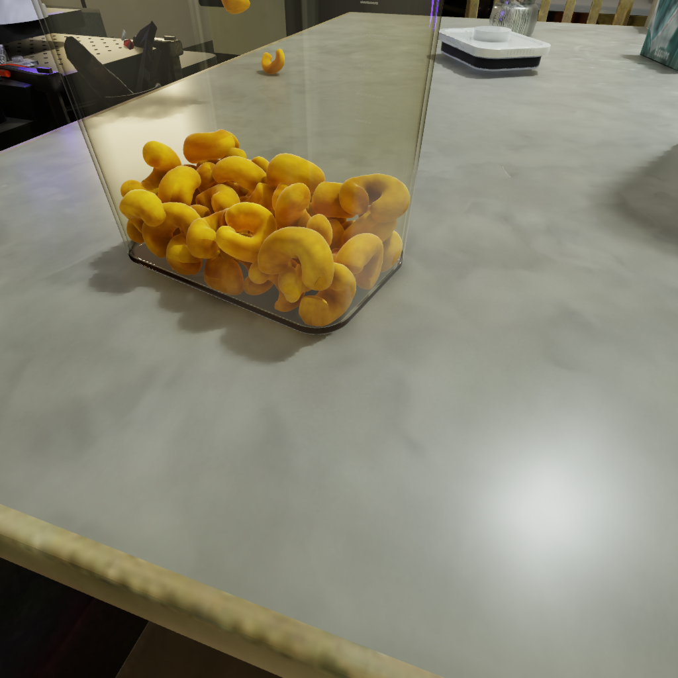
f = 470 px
**Pick the nearer of the surface at [155, 280] and the white lid at pixel [496, 50].**
the surface at [155, 280]

**the surface at [52, 86] further from lens than the surface at [540, 14]
Reply YES or NO.**
NO

**Of the surface at [421, 399] and the surface at [633, 627], which is a longer way from the camera?**
the surface at [421, 399]

**How far from the white lid at pixel [496, 50] is the surface at [633, 627]?**
approximately 63.7 centimeters

**Guess how far the surface at [618, 118] is from the lens.**
approximately 47.5 centimeters

